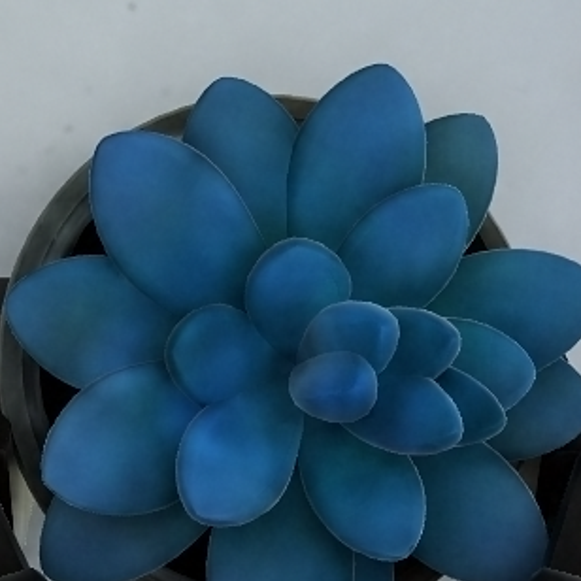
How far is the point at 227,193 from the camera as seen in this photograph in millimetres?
137

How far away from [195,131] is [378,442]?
0.120 feet

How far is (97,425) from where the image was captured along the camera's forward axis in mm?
128

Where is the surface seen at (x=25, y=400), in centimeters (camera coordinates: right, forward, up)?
(-2.9, 14.5, -1.2)

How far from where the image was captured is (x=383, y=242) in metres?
0.139

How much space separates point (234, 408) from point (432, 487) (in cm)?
2.3

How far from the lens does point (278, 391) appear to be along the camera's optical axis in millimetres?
145

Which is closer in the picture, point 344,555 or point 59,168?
point 344,555

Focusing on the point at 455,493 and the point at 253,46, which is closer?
the point at 455,493

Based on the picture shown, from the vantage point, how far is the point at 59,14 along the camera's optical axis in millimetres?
216

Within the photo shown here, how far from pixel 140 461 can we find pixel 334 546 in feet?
0.075

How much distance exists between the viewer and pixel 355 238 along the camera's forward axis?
0.462 feet

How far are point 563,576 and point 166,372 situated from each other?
4.4 centimetres

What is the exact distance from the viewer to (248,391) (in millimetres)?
142

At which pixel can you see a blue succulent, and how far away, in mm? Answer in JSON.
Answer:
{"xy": [238, 359], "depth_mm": 140}

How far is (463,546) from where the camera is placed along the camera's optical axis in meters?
0.138

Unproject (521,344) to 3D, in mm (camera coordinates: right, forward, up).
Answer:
(24, 139, -5)
